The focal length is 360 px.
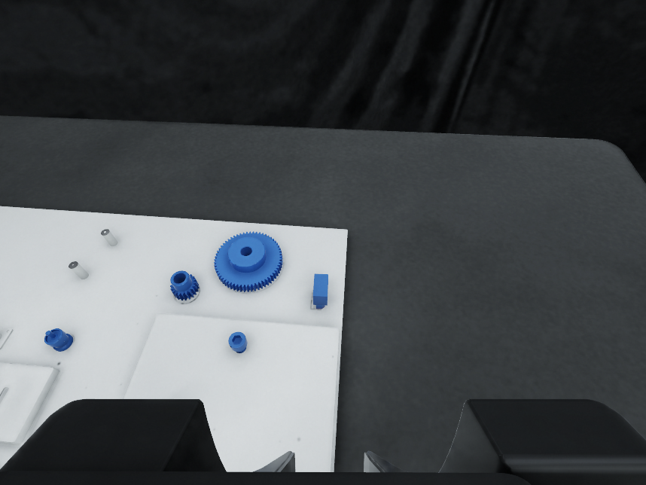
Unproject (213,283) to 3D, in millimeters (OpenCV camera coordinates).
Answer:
(-100, 37, 329)

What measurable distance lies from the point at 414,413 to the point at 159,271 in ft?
0.826

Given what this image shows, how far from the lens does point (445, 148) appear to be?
0.451 m

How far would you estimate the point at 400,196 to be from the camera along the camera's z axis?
1.317 ft

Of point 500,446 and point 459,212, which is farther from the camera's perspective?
point 459,212

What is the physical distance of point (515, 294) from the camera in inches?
12.95

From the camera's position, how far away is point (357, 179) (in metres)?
0.418

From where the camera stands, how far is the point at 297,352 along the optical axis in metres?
0.277

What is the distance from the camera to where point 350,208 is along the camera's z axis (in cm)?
39.1

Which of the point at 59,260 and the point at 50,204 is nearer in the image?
the point at 59,260

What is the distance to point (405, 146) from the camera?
1.488ft

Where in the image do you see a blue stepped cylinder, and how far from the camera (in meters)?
(59, 340), 0.282 meters

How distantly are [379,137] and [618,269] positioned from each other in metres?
0.291

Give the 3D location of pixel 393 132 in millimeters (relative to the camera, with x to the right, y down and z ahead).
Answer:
(93, -146, 470)

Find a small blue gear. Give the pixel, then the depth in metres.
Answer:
(184, 290), 0.311 metres

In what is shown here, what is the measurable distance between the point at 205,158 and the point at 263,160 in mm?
72

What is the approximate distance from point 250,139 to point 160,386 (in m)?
0.312

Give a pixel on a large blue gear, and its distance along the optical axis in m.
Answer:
(252, 254), 0.323 m

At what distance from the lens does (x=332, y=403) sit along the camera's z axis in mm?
256

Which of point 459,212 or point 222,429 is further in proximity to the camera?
point 459,212
